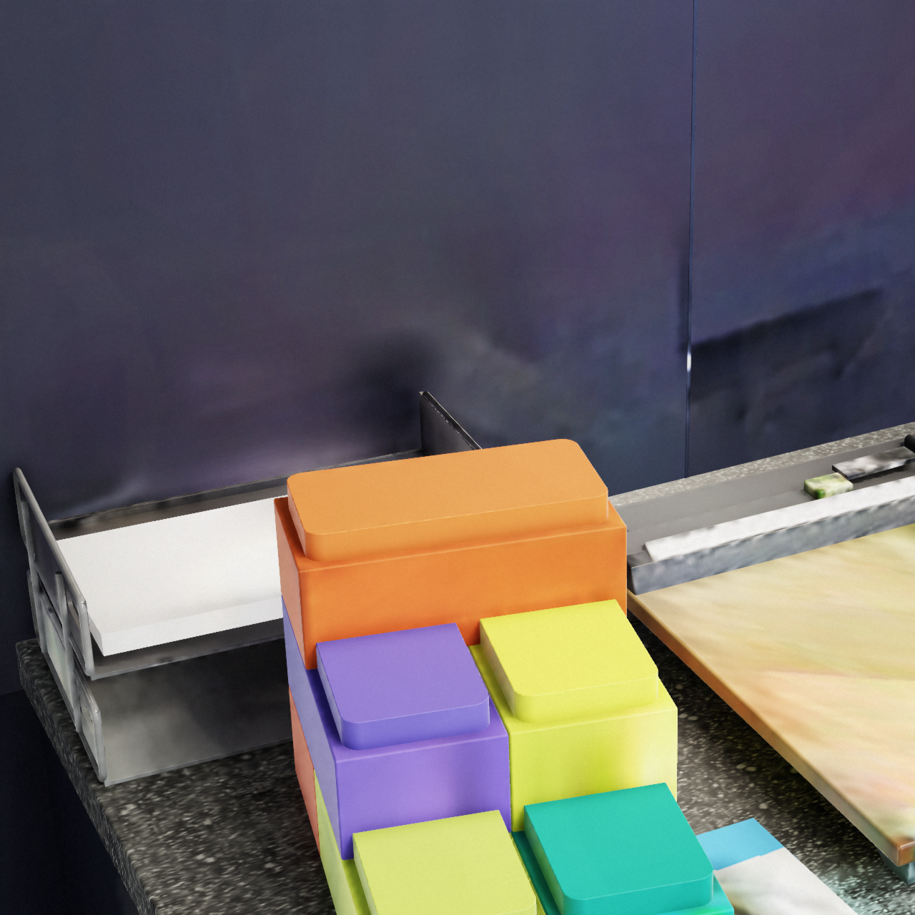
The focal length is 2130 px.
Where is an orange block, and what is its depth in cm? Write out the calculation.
Position in the image: (364, 577)
Edges: (279, 575), (624, 523)
Apparent size = sqrt((624 - 279)^2 + (575 - 523)^2) = 349 px
Physical size: about 20.5 cm
Distance from the camera = focal length * physical size / apparent size = 2130 * 20.5 / 349 = 125.1 cm
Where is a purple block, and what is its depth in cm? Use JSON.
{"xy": [399, 748], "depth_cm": 116.6}
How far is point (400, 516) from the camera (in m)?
1.232
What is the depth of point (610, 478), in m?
1.713
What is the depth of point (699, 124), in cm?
161.6
